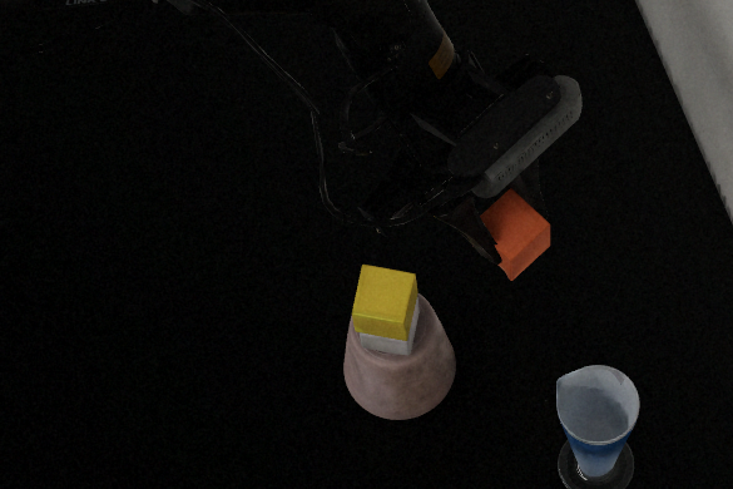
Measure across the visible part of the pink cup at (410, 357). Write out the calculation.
Real size ≈ 7.6 cm
Edge pixels: (345, 379), (450, 344)
Size in the image = √((450 − 345)² + (379 − 344)²) = 111 px
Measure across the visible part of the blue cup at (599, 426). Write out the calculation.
Real size ≈ 4.4 cm
Edge pixels: (562, 426), (633, 426)
Size in the image = 633 − 562 = 71 px
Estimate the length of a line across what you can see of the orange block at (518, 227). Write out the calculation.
Real size ≈ 3.4 cm
Edge pixels: (496, 248), (536, 211)
Size in the image = √((536 − 496)² + (248 − 211)²) = 54 px
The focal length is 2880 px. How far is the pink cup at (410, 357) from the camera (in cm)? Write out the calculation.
Depth = focal length × real size / size in the image = 2880 × 7.6 / 111 = 197.2 cm
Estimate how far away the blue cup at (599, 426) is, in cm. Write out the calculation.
Depth = focal length × real size / size in the image = 2880 × 4.4 / 71 = 178.5 cm
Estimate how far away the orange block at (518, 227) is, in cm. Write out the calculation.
Depth = focal length × real size / size in the image = 2880 × 3.4 / 54 = 181.3 cm
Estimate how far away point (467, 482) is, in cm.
191.8
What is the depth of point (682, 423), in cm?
193.0
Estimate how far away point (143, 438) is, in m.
1.937
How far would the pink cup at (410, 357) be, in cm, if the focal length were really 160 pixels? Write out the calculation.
Depth = focal length × real size / size in the image = 160 × 7.6 / 111 = 11.0 cm
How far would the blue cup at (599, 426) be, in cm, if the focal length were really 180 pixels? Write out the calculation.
Depth = focal length × real size / size in the image = 180 × 4.4 / 71 = 11.2 cm
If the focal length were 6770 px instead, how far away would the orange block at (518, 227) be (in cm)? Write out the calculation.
Depth = focal length × real size / size in the image = 6770 × 3.4 / 54 = 426.3 cm
